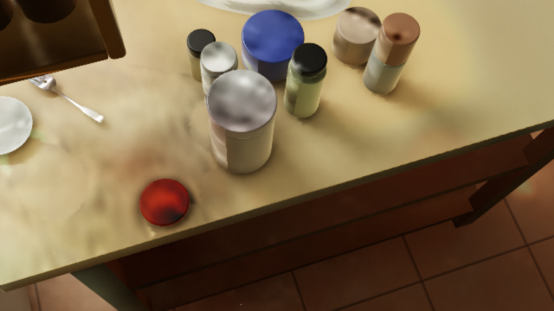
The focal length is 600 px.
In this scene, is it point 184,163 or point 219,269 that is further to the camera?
point 219,269

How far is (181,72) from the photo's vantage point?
98.4 centimetres

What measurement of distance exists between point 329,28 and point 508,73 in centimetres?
31.1

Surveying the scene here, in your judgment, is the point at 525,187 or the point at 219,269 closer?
the point at 219,269

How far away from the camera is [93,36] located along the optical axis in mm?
429

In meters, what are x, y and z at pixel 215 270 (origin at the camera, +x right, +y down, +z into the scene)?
(-0.162, 0.307, 1.606)

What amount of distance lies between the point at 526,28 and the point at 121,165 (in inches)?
28.50

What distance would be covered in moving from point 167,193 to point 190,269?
1.290ft

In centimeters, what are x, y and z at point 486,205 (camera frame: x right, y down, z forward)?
(57.0, 13.6, 164.8)

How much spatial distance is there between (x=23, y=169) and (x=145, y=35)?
0.29 meters

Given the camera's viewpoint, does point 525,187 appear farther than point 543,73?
Yes

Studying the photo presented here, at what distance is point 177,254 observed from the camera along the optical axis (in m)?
1.25

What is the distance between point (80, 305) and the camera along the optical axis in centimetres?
171.4

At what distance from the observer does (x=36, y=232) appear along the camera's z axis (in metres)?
0.87

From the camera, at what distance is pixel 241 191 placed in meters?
0.91

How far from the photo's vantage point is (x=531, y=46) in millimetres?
1039

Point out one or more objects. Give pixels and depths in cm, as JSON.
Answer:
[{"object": "tall slim cylinder", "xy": [389, 58], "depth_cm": 88.4}, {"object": "red lid", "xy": [159, 205], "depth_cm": 88.8}, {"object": "silver-grey cylindrical container", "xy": [246, 106], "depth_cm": 79.2}, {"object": "fork", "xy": [47, 86], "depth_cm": 94.5}, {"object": "green bottle", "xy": [301, 104], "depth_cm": 91.7}]

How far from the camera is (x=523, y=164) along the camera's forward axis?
137.4 cm
